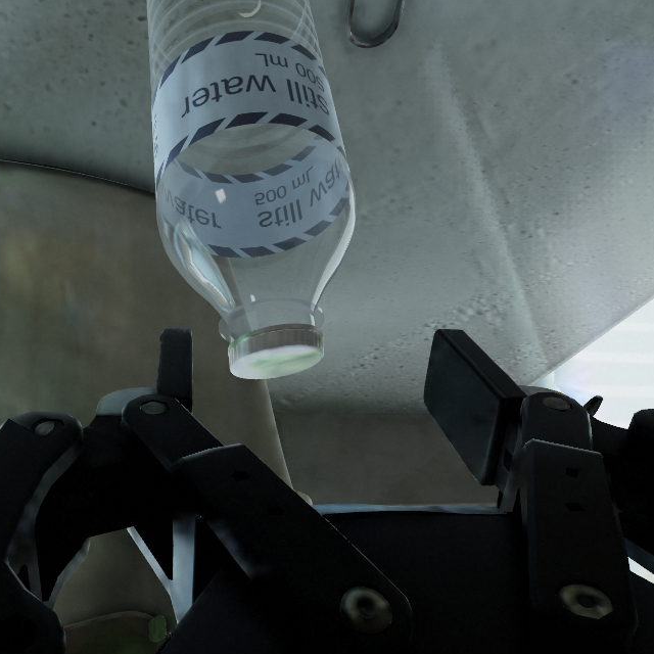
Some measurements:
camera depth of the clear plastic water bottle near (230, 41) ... 8.1in
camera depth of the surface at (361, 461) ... 29.0in
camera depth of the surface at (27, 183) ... 13.7in
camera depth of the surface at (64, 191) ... 14.0in
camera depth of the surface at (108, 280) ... 13.3in
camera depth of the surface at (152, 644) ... 16.6in
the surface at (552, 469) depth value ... 4.2in
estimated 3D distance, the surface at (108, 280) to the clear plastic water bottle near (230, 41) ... 6.7in
